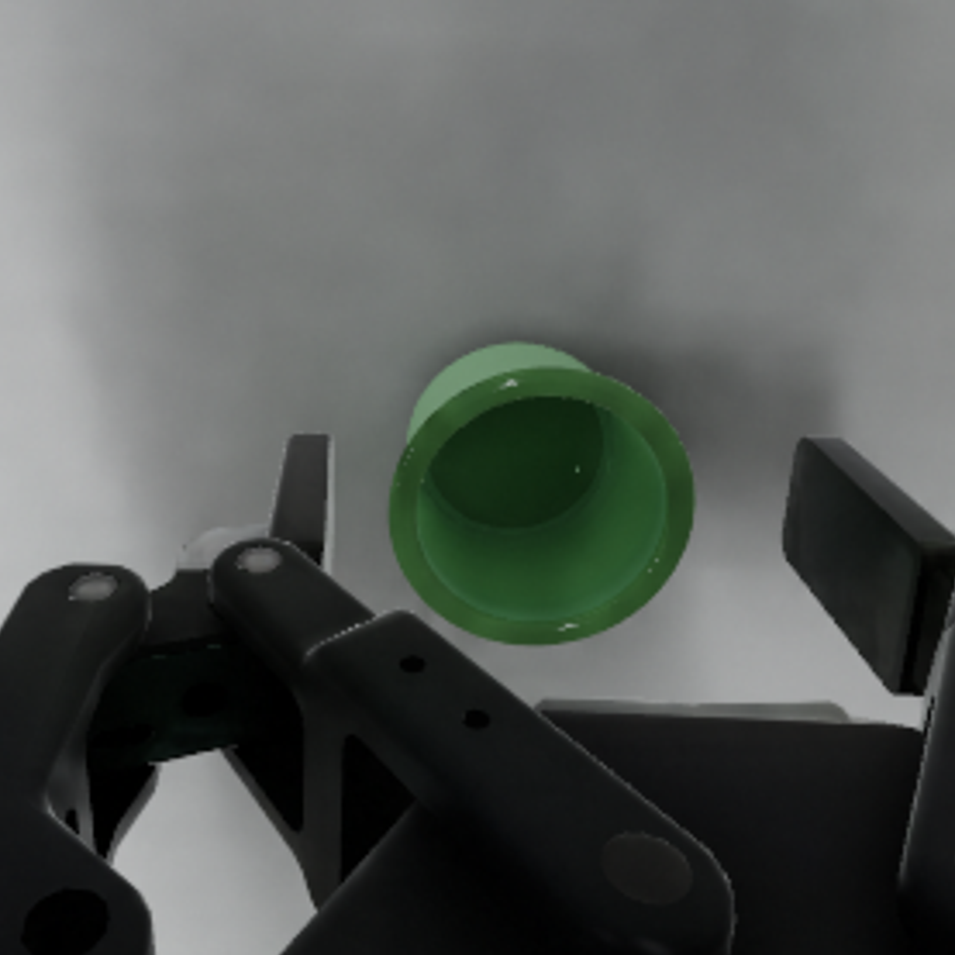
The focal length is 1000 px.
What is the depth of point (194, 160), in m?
0.197
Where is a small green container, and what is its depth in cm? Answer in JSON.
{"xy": [574, 494], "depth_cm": 21.1}
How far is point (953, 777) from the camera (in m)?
0.078
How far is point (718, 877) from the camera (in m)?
0.068
